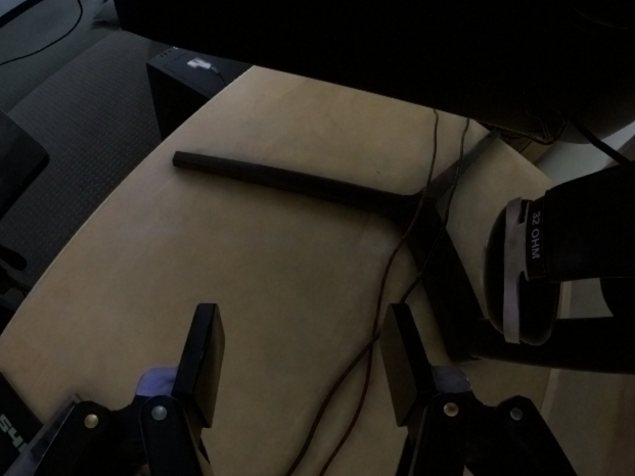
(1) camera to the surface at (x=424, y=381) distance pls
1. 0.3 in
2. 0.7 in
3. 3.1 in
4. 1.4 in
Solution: 3.
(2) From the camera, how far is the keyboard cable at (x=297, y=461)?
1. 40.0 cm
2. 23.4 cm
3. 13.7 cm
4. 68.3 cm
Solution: 2.
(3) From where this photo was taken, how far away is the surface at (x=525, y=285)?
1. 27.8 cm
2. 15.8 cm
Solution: 2.
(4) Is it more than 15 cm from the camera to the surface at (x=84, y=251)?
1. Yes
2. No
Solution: 1.
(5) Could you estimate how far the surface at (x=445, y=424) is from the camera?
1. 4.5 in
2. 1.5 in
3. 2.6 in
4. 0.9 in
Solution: 3.
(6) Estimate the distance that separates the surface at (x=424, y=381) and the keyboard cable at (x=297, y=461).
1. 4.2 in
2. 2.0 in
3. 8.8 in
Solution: 3.
